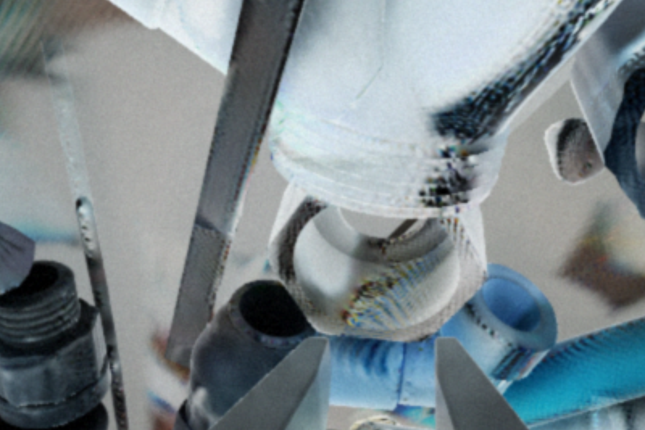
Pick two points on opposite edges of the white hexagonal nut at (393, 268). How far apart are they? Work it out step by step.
True size ≈ 5.0 cm
Edge pixels: (264, 254), (486, 279)
Apparent size = √((486 - 264)² + (279 - 254)²) = 223 px
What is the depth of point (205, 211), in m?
0.16
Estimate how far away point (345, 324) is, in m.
0.18
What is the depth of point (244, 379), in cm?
18.6
